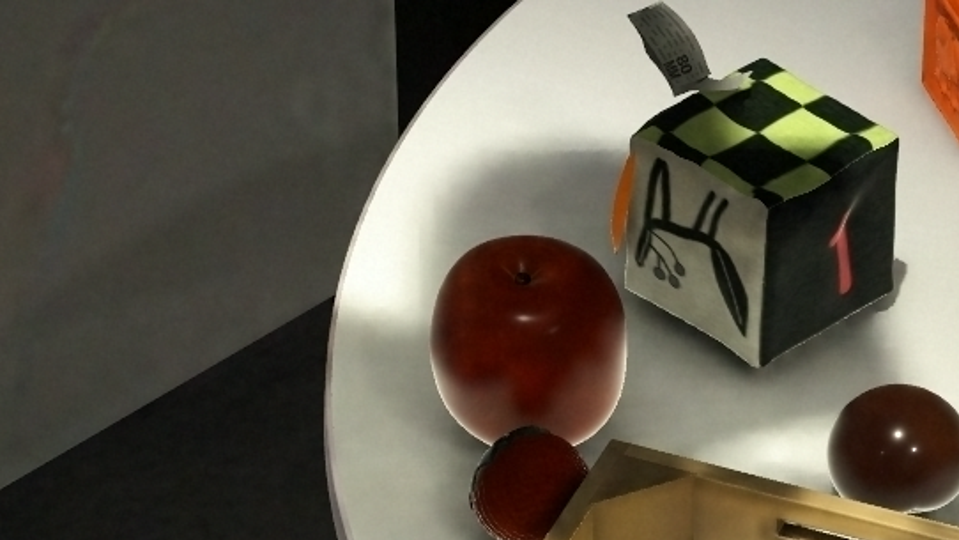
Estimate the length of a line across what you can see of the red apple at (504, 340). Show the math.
Actual size ≈ 7.3 cm
Edges: (429, 340), (625, 340)
Apparent size = 625 − 429 = 196 px
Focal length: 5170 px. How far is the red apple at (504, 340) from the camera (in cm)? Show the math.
Depth = focal length × actual size ÷ apparent size = 5170 × 7.3 ÷ 196 = 192.6 cm
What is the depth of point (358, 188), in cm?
322.9
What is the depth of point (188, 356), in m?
3.18
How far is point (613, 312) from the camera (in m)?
1.92
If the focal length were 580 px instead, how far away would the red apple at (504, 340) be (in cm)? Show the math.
Depth = focal length × actual size ÷ apparent size = 580 × 7.3 ÷ 196 = 21.6 cm
